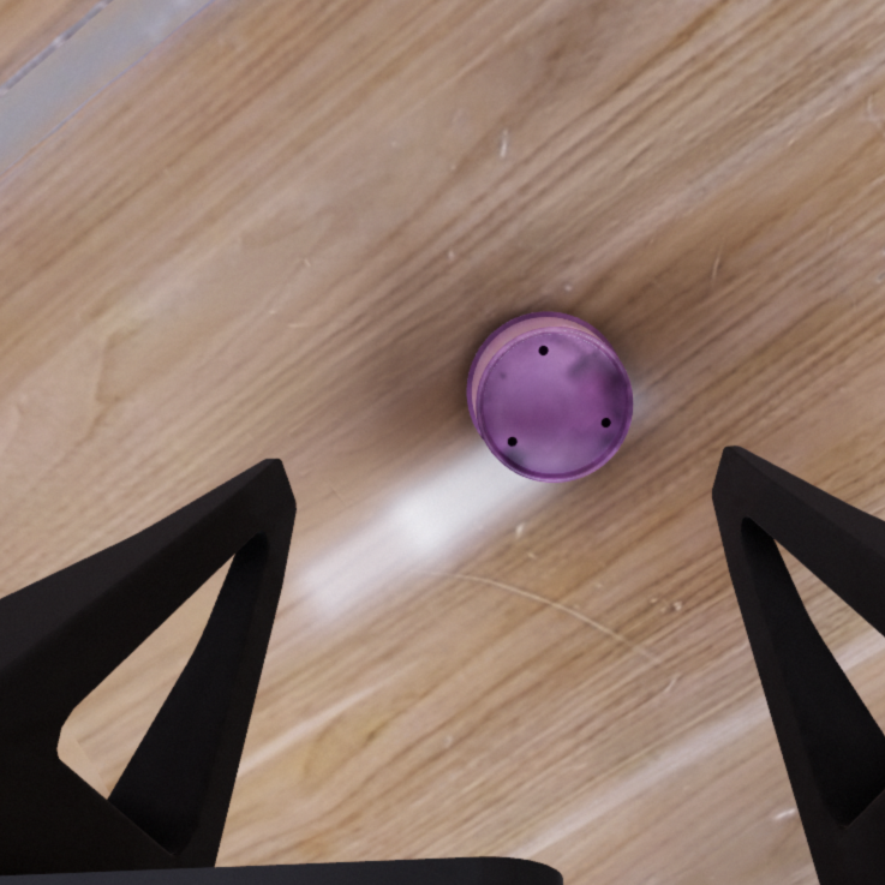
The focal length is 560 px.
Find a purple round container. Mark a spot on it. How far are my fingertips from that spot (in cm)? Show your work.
Where the fingertips would meet: at (504, 475), depth ~ 11.6 cm
Purple round container: at (581, 396), depth ~ 17.6 cm
Ahead = object depth - fingertip depth = 17.6 - 11.6 = 6.0 cm
Right of the fingertips ~ 2.3 cm
Down from the fingertips ~ -2.0 cm
Straight-line distance = sqrt(ahead**2 + right**2 + down**2) = sqrt(6.0**2 + 2.3**2 + (-2.0)**2) = 6.7 cm
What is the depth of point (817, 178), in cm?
20.2
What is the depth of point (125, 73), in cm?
19.2
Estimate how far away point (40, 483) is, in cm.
21.7
